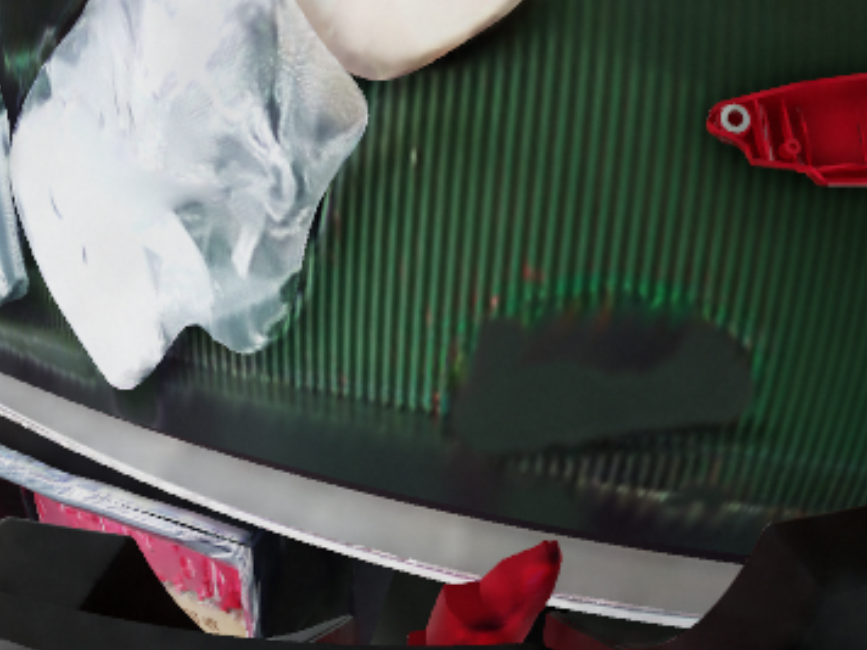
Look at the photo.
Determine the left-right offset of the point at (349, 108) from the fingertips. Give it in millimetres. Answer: Roughly 34 mm to the left.
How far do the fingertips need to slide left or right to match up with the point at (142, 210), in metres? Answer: I'd say 0.148 m to the left.
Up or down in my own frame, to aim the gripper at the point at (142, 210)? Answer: It's up in the gripper's frame.
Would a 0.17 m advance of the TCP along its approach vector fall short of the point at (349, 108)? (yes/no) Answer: No
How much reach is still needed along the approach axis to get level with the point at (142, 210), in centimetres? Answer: 14.9 cm.
